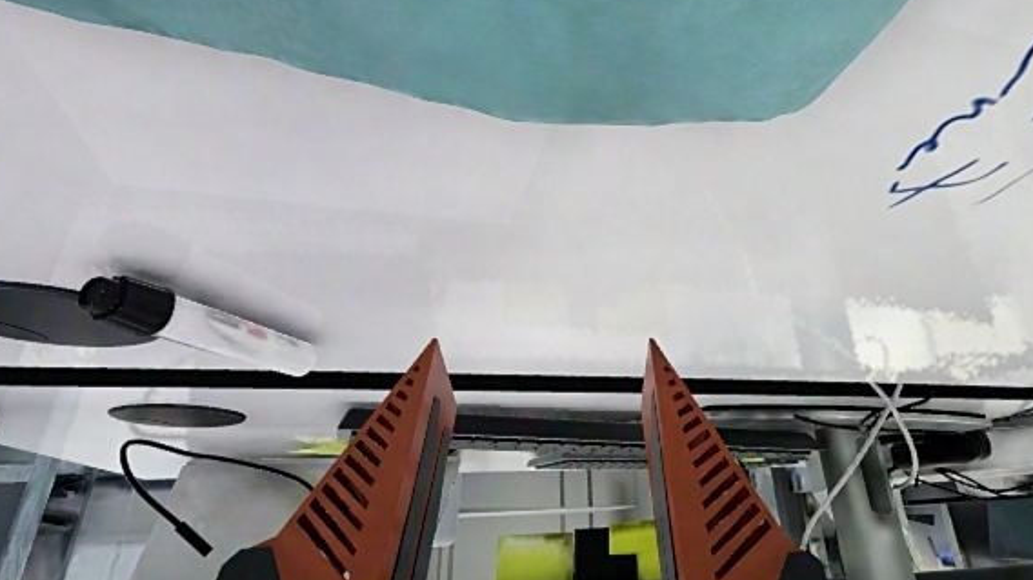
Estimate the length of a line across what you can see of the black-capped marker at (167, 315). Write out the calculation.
True size ~ 11.4 cm
Edges: (80, 291), (316, 358)
Size in pixels = sqrt((316 - 80)**2 + (358 - 291)**2) = 245 px
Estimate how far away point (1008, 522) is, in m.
1.177
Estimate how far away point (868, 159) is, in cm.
19.0
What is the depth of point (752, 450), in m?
0.553
